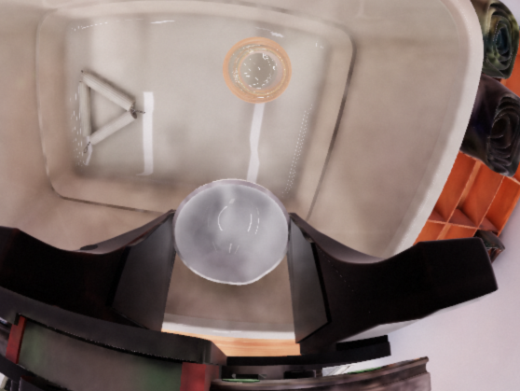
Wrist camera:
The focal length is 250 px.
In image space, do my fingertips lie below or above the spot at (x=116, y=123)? In the camera image, the fingertips are below the spot at (x=116, y=123).
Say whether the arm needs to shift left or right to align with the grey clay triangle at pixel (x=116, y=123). Left, as far as I can tell.
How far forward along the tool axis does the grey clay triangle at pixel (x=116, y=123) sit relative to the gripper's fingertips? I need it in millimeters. Approx. 94 millimeters.
